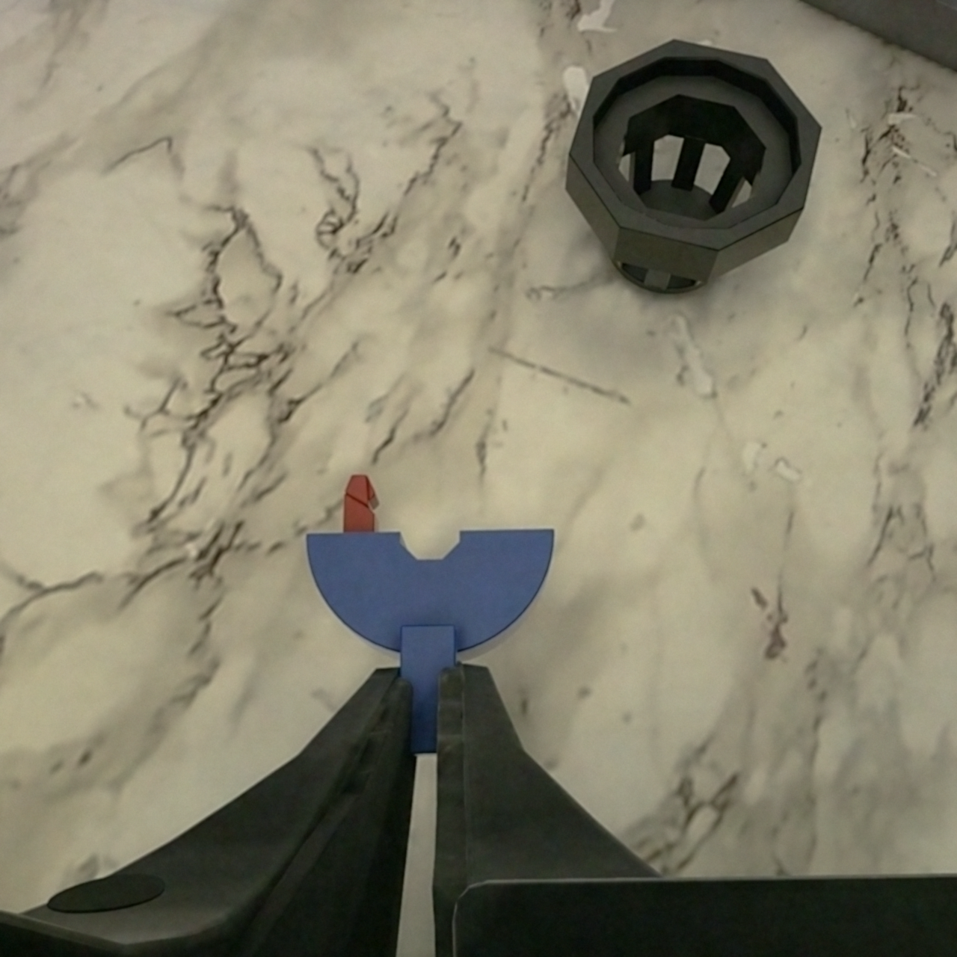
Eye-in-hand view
I need to know whether the net cup is less than 30 cm from the hand's fingertips. Reply YES or NO. -> YES.
